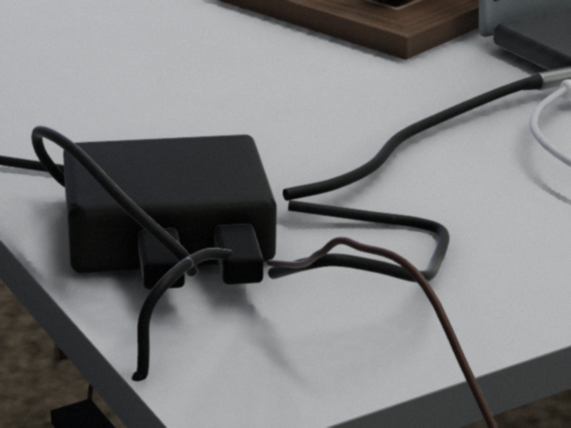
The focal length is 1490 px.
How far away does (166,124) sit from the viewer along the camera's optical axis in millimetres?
652

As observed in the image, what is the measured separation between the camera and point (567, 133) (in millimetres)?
652

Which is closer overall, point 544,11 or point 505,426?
point 544,11

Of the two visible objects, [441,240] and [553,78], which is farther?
[553,78]

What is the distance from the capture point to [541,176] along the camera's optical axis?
0.61 meters

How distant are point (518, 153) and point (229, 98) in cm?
13.6

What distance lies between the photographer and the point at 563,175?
2.014ft

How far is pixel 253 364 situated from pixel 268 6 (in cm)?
33.0

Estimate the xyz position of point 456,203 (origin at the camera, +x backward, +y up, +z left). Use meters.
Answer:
(-0.589, 0.004, -0.067)

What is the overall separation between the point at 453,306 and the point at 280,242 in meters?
0.07

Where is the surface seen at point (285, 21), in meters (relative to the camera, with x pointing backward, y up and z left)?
(-0.769, 0.099, 0.000)

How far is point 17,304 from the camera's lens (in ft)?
6.30

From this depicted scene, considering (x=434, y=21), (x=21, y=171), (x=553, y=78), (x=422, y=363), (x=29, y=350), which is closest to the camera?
(x=422, y=363)

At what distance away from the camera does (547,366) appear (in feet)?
1.62

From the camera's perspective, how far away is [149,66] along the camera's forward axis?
2.337 feet

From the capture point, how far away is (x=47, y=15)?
773 millimetres

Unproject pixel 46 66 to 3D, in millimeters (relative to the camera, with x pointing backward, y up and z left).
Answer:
(-710, 70, 113)

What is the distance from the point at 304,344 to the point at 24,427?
1.24m

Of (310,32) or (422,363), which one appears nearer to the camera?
(422,363)

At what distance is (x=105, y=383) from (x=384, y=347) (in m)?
0.09

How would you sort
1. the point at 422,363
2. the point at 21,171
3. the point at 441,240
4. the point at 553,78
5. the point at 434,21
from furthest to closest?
1. the point at 434,21
2. the point at 553,78
3. the point at 21,171
4. the point at 441,240
5. the point at 422,363

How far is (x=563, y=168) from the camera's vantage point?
2.034ft

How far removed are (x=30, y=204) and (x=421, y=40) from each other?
23.7 centimetres
